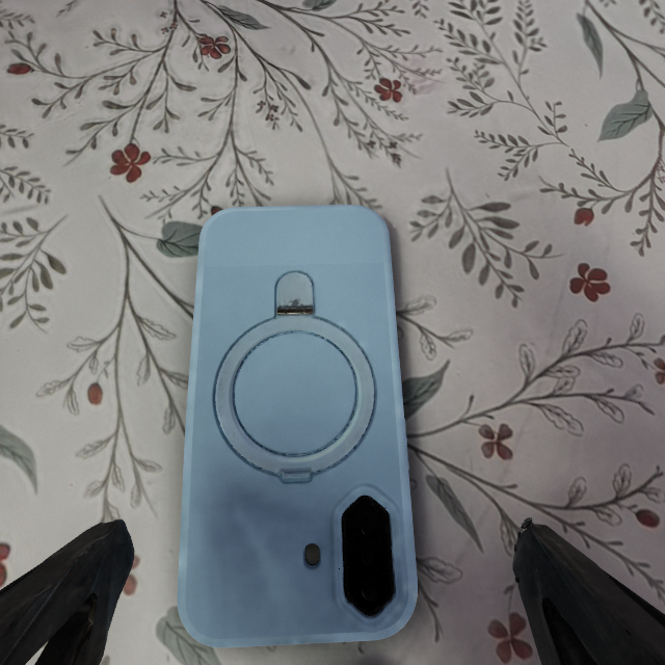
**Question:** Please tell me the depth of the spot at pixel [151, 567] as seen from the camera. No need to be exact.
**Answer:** 13 cm

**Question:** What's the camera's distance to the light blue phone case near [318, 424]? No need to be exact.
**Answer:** 13 cm

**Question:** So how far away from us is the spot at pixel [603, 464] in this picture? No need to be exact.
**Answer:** 14 cm

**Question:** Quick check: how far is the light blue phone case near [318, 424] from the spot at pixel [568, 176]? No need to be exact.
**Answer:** 16 cm

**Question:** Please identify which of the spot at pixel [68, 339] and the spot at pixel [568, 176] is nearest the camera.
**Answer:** The spot at pixel [68, 339]

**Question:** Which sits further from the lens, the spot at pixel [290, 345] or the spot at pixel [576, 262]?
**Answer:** The spot at pixel [576, 262]

